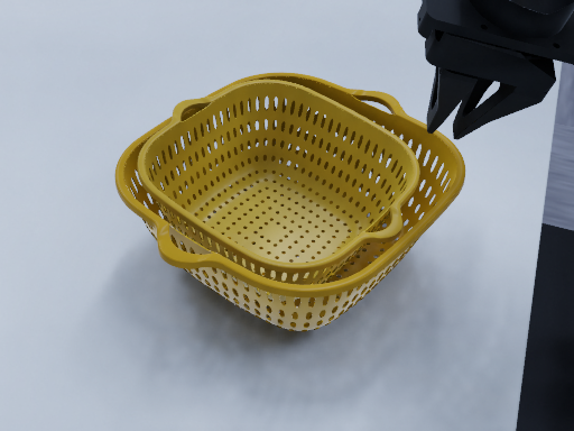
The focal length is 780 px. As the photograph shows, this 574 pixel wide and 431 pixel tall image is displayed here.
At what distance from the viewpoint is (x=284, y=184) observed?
1.968ft

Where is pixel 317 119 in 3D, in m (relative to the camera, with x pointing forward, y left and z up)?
(0.580, -0.023, 0.071)

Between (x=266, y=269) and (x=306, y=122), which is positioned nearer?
(x=266, y=269)

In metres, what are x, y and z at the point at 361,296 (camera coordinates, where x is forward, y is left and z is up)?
(0.488, -0.047, -0.051)

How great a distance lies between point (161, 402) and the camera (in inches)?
18.15

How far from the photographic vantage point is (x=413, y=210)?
562 millimetres

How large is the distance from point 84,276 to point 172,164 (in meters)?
0.097

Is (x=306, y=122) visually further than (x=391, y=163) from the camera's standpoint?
Yes

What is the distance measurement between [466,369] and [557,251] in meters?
0.903

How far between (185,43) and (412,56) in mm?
225

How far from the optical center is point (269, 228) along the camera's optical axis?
0.565 m

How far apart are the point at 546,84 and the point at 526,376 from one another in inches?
31.11

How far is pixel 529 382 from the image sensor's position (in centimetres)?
111.4

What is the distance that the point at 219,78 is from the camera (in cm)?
73.2

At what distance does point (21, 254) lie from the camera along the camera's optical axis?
1.808ft

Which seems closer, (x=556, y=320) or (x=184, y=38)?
(x=184, y=38)

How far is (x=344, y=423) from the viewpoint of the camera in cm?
45.3
